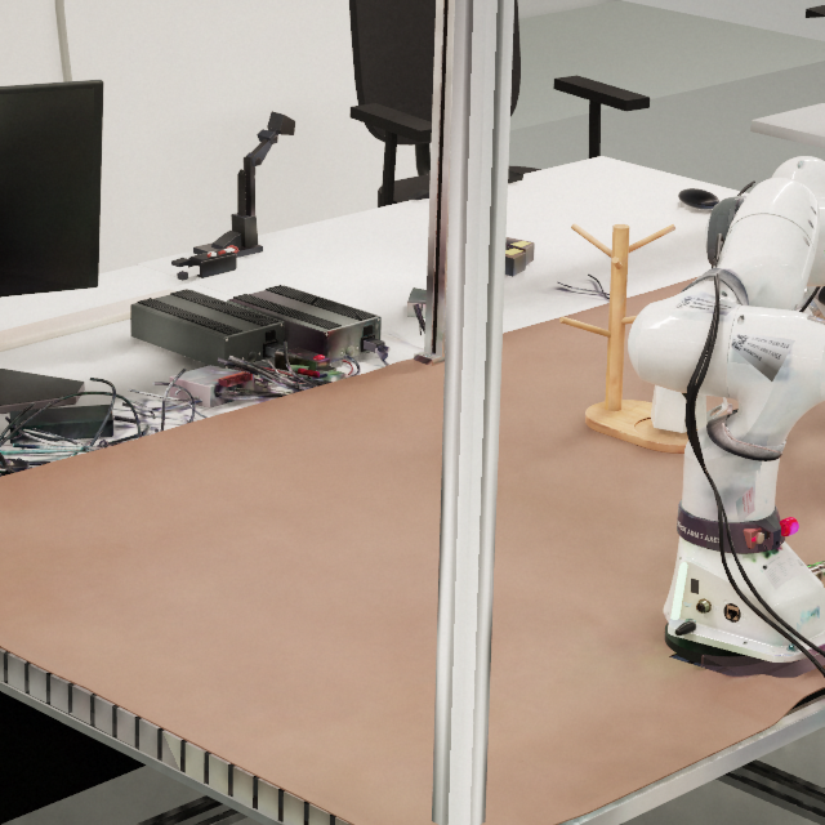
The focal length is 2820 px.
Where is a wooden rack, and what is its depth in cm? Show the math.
Position in the image: (632, 426)
Edges: (614, 224), (627, 441)
Apparent span = sqrt((627 - 614)^2 + (441 - 224)^2) = 217 px
Physical span: about 31.5 cm
Depth = focal length * physical span / apparent span = 2820 * 31.5 / 217 = 409.4 cm
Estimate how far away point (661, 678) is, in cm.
330.8
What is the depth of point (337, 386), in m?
4.268
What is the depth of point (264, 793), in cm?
303.7
